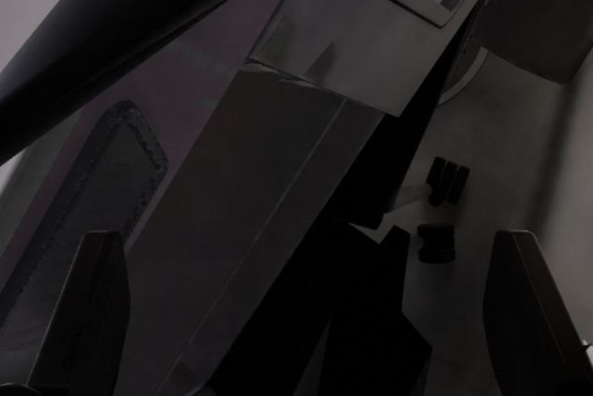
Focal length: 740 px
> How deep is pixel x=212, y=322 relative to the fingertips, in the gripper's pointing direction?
285 millimetres
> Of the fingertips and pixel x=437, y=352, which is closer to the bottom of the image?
pixel x=437, y=352
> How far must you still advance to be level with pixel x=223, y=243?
221 millimetres
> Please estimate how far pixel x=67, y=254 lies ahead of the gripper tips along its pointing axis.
42 millimetres
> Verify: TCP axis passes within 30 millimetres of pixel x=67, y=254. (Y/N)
N
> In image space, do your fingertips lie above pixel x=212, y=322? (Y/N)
Y
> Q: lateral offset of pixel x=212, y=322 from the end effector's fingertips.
58 millimetres left
